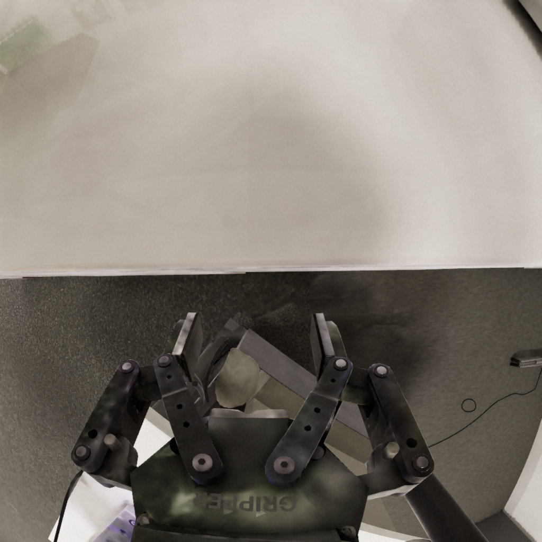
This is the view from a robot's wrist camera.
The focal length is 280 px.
camera depth of the point at 468,164: 4 inches
depth of the point at 309,479: 3 inches
the point at 527,335 camera depth: 38 inches
range to the point at 503,84: 4 inches
the point at 503,84 → the point at 501,332 length: 54 inches
